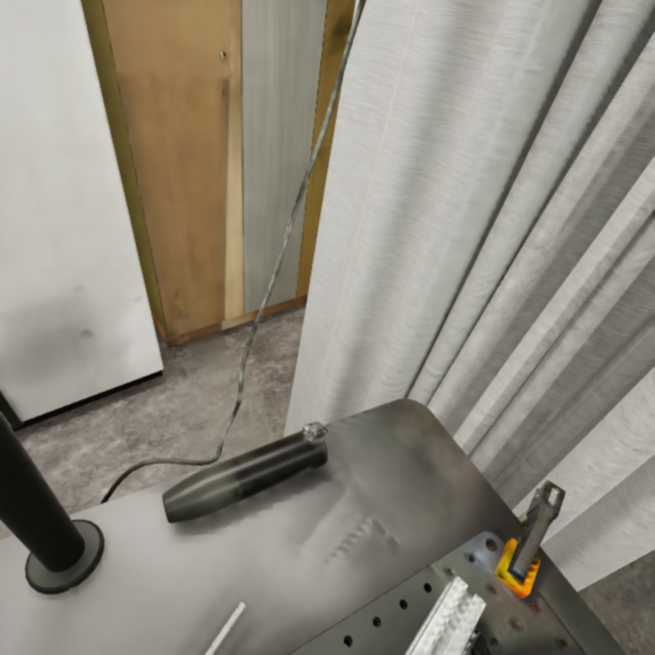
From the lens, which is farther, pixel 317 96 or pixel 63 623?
pixel 317 96

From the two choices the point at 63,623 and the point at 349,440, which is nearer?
the point at 63,623

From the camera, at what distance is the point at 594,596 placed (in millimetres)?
1197

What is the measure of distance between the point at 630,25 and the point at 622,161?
0.491ft

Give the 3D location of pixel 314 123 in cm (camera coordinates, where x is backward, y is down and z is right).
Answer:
(-141.8, -78.8, -4.9)

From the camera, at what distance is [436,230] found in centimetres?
53.1

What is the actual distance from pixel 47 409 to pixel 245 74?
132.9cm

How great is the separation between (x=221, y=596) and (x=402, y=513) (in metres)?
0.174

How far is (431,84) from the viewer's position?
0.525 meters

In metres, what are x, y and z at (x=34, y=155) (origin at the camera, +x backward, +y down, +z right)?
(-0.869, -0.408, -0.694)

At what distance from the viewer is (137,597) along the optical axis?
0.281 m

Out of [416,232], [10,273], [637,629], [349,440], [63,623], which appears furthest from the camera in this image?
[637,629]

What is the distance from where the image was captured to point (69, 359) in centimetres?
124.0

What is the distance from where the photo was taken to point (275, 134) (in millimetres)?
1349

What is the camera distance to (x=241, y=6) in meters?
1.062

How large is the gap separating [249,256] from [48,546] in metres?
1.447

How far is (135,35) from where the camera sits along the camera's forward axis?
0.956 meters
